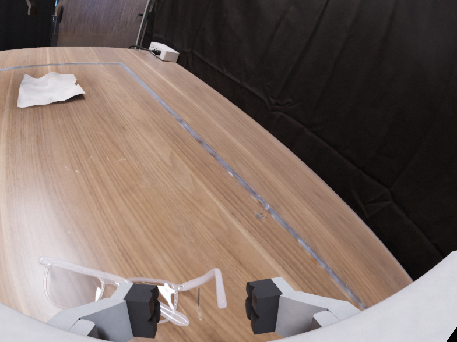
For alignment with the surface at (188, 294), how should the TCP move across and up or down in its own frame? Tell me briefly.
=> Shift 1.2 cm left and 7.2 cm down.
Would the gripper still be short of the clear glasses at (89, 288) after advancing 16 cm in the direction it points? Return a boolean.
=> False
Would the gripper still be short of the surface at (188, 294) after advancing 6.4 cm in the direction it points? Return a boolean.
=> True
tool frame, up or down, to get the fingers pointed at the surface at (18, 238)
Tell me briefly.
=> The gripper should go down.
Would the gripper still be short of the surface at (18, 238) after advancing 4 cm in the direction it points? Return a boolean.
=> True
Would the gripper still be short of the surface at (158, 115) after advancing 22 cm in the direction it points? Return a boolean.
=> True
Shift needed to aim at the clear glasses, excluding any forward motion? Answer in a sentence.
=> For the TCP to aim directly at the clear glasses, the required in-plane correction is 10.5 cm left and 5.6 cm down.
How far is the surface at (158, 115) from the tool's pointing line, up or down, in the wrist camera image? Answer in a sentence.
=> In the eye-in-hand camera, the up/down gap between the gripper's aim and the surface at (158, 115) is 18.9 cm up.
